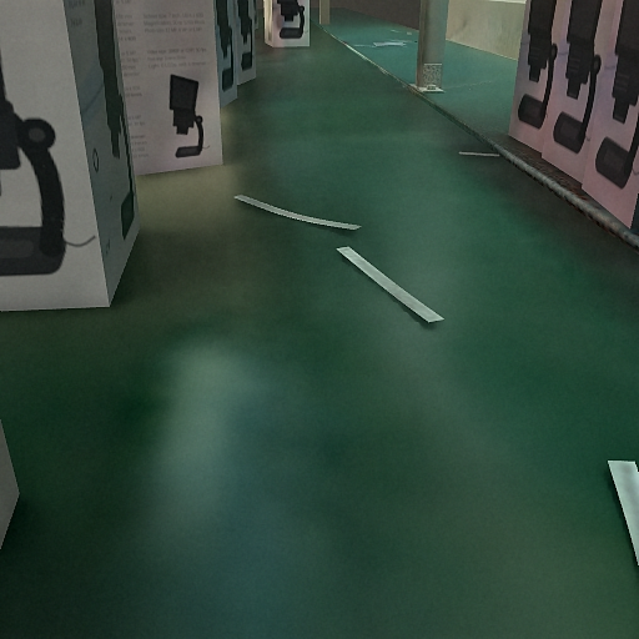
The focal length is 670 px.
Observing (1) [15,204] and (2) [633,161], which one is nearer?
(1) [15,204]

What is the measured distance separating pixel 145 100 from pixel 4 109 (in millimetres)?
311

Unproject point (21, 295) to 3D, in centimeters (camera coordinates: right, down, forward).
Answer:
(-17.1, -1.4, 38.2)

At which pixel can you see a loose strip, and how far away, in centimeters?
(422,312), 38.1 centimeters

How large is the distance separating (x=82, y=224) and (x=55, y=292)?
46 mm

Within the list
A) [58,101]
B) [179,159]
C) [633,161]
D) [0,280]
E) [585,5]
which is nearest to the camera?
[58,101]

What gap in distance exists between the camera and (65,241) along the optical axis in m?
0.37

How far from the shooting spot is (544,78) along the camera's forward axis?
0.70 metres

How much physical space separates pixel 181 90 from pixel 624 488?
1.793ft

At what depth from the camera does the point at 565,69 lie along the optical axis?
0.63m

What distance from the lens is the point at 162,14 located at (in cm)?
60.9

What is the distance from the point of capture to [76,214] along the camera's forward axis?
0.36 m

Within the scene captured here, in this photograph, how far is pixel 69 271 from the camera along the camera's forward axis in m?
0.38

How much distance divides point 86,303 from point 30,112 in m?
0.11

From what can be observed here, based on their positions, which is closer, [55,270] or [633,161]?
[55,270]

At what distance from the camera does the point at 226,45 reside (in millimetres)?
1007

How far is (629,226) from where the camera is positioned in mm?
497

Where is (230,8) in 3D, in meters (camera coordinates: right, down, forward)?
(-0.136, -0.474, 1.014)
